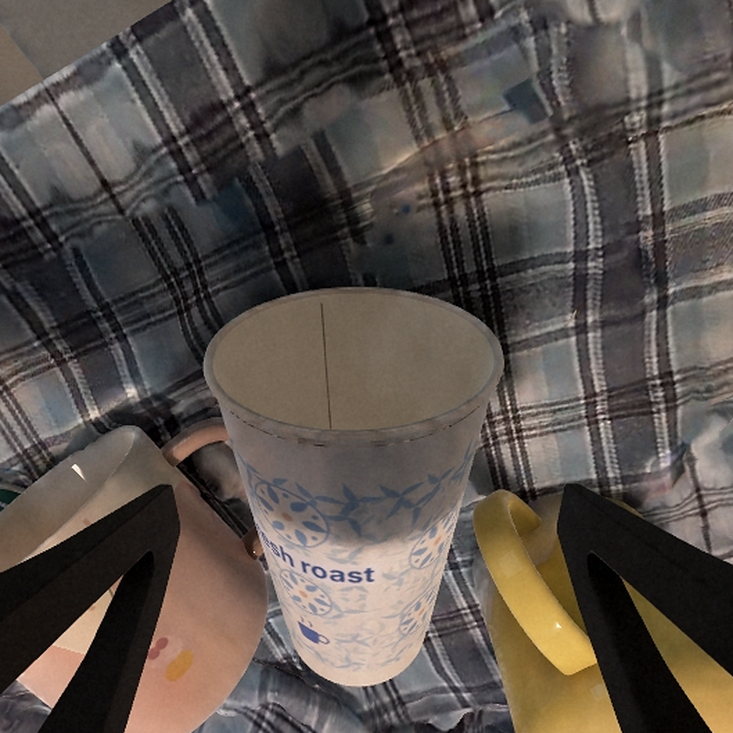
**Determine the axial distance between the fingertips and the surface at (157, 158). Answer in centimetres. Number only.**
9.4

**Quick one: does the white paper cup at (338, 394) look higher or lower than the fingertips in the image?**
higher

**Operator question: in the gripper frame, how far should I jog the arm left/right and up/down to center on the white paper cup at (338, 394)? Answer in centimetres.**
left 0.9, down 2.2

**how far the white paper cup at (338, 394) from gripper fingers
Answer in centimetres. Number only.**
9.2

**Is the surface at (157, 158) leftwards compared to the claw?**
yes

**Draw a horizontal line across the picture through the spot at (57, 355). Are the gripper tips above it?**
no

